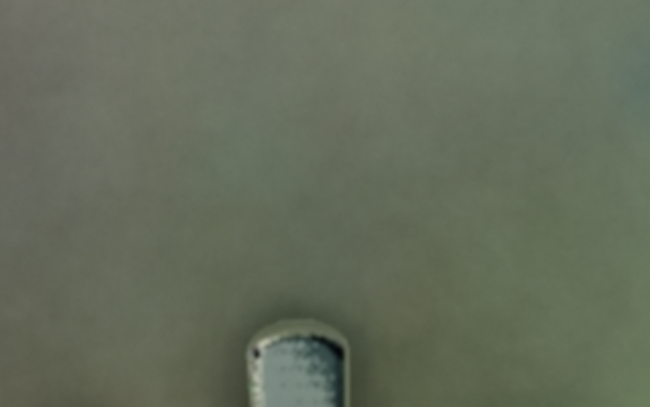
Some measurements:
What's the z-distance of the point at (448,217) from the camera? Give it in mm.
103 millimetres

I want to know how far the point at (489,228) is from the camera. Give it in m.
0.104 metres

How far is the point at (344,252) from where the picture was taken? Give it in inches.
4.2 inches

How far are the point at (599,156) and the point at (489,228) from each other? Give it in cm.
1.2 centimetres

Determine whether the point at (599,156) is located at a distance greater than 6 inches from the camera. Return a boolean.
false

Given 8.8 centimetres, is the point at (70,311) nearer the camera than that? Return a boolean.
false

